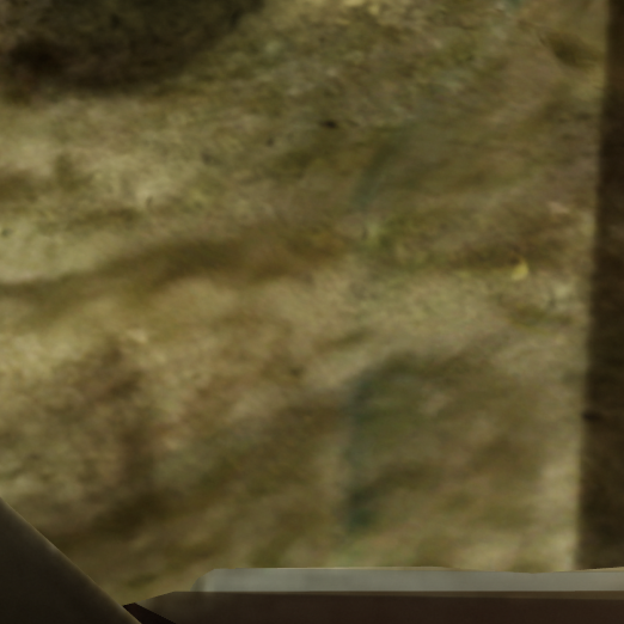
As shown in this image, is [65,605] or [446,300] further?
[446,300]

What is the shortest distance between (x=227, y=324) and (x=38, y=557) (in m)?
0.235

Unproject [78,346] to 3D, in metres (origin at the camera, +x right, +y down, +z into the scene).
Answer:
(-0.056, 0.008, 0.270)

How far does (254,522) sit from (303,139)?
9.6cm

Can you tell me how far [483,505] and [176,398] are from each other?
0.246ft

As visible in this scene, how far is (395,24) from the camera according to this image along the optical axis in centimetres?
29.4

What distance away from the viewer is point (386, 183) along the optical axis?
282mm

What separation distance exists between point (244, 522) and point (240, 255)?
64 mm

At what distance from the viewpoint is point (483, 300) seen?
275mm

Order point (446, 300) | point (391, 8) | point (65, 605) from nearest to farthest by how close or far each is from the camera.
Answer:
point (65, 605) < point (446, 300) < point (391, 8)

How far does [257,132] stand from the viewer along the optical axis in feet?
0.936

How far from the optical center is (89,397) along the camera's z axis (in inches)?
10.51

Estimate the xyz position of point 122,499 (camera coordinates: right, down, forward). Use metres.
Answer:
(-0.044, 0.043, 0.261)

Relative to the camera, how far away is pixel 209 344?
0.888 feet

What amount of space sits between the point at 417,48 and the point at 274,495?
0.121 m

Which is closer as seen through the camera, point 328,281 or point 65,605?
point 65,605

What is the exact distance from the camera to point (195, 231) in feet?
0.912

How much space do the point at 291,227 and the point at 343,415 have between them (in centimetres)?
4.8

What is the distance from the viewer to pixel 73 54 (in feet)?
0.951

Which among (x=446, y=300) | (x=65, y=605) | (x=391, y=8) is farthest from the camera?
(x=391, y=8)

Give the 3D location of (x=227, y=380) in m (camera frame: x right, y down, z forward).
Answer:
(-0.020, 0.016, 0.269)

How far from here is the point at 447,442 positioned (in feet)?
0.873
